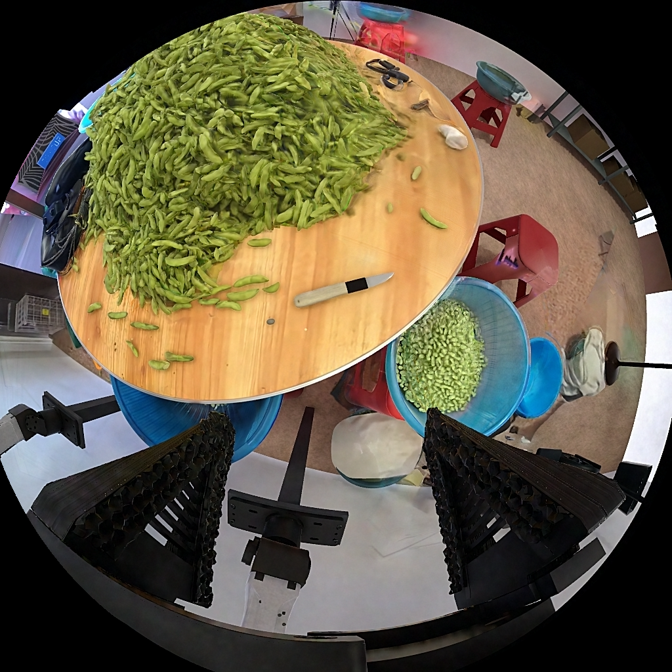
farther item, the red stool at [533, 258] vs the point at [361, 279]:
the red stool at [533, 258]
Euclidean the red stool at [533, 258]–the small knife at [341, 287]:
84 cm
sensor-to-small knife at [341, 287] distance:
36 cm
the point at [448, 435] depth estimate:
7 cm
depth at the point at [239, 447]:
39 cm
